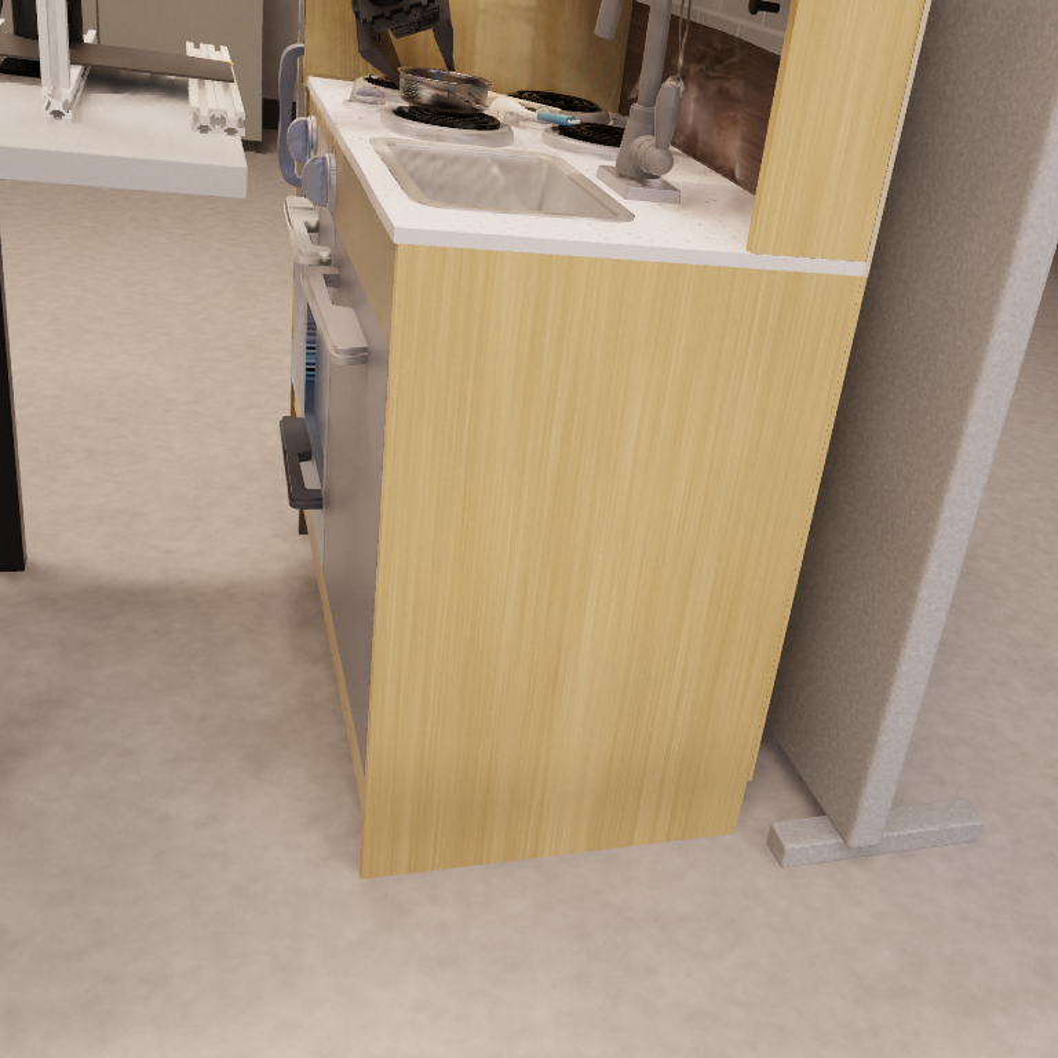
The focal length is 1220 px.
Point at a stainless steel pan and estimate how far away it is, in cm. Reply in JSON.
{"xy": [469, 99], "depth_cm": 118.6}
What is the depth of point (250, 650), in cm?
142.1
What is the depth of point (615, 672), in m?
1.115
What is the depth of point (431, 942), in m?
1.070
